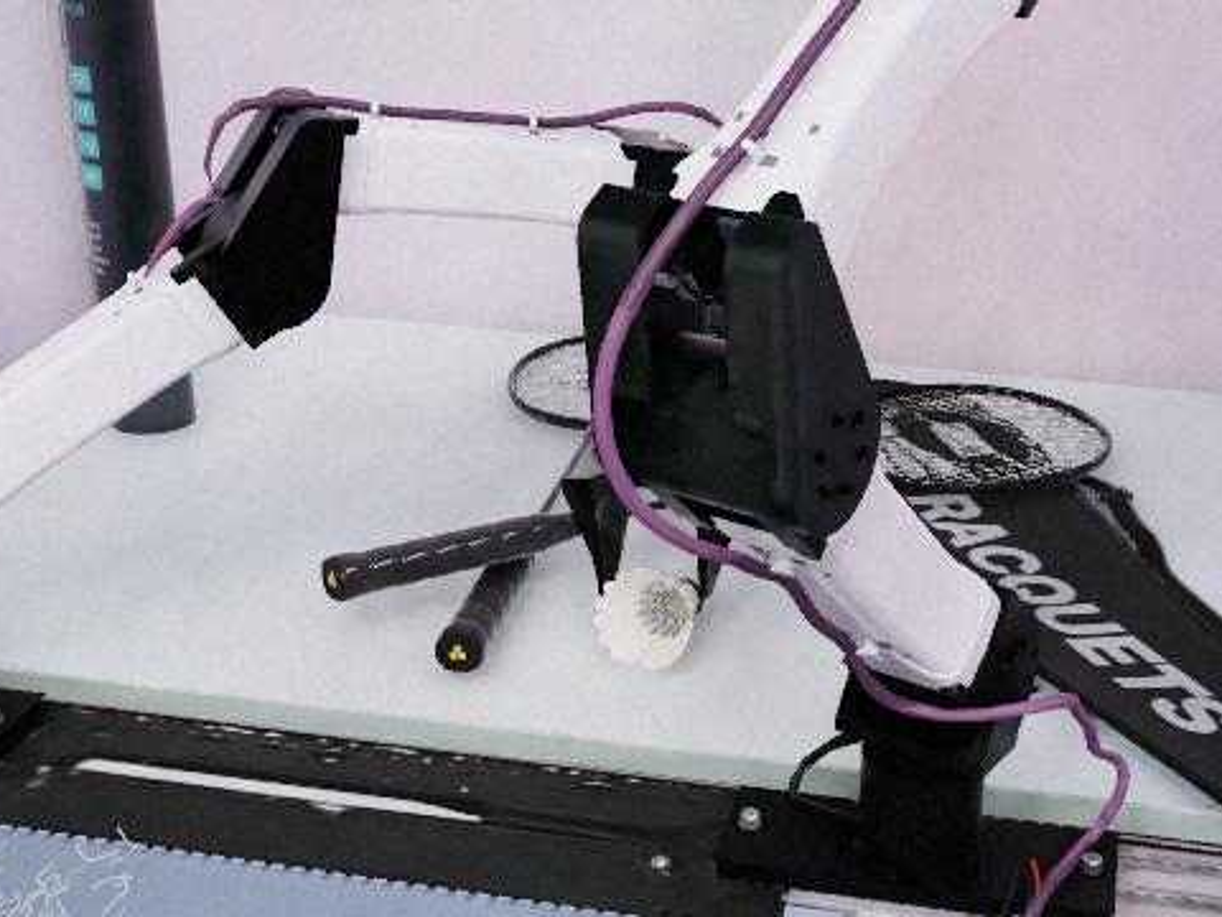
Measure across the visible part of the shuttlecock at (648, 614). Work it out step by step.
Real size ~ 5.8 cm
Edges: (640, 661), (657, 571)
Size in the image = sqrt((657 - 640)**2 + (661 - 571)**2) = 92 px
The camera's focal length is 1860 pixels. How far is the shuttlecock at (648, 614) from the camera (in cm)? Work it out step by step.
Distance = focal length * real size / size in the image = 1860 * 5.8 / 92 = 117.3 cm
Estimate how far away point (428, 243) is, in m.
1.762
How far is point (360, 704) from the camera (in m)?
1.101
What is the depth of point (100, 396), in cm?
103.4
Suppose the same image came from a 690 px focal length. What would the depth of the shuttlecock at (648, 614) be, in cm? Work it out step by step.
Distance = focal length * real size / size in the image = 690 * 5.8 / 92 = 43.5 cm
